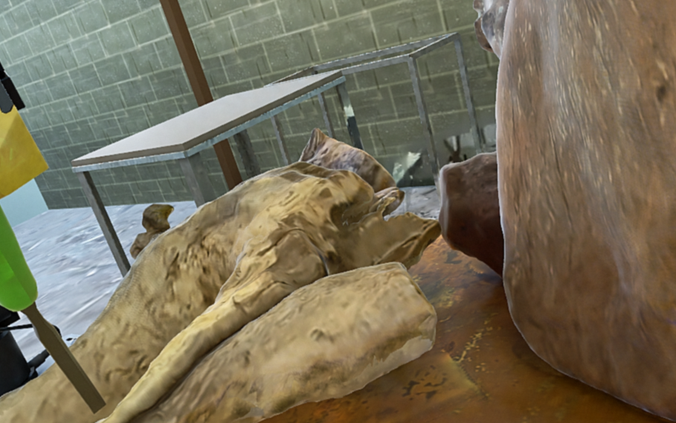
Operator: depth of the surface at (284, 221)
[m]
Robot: ~0.462 m
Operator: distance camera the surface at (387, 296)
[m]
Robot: ~0.400 m
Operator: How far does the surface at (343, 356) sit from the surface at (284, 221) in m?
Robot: ~0.119 m
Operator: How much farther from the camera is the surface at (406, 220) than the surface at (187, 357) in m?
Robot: ~0.115 m
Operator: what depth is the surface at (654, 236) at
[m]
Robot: ~0.303 m
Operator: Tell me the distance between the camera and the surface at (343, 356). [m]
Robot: ~0.390 m
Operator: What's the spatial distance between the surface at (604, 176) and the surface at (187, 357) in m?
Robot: ~0.264 m
